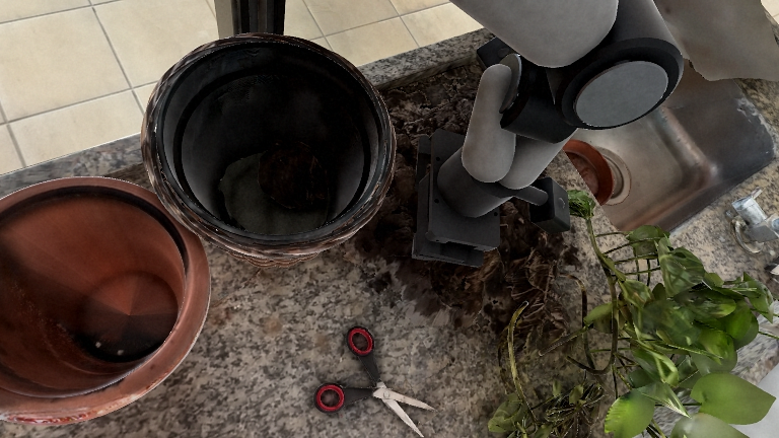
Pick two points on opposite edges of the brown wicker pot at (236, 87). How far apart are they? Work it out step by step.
Actual size ~ 20.8 cm
Edges: (157, 82), (378, 208)
Apparent size = sqrt((378 - 157)**2 + (208 - 82)**2) = 254 px
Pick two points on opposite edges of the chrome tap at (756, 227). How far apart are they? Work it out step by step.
Actual size ~ 5.9 cm
Edges: (743, 208), (765, 241)
Apparent size = sqrt((765 - 743)**2 + (241 - 208)**2) = 40 px
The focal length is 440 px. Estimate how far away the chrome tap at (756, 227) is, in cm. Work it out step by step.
Depth = focal length * actual size / apparent size = 440 * 5.9 / 40 = 64.9 cm
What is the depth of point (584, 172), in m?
0.876
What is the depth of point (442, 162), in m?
0.385
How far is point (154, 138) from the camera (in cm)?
34.9
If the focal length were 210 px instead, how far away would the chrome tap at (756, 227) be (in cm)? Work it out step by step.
Depth = focal length * actual size / apparent size = 210 * 5.9 / 40 = 31.0 cm
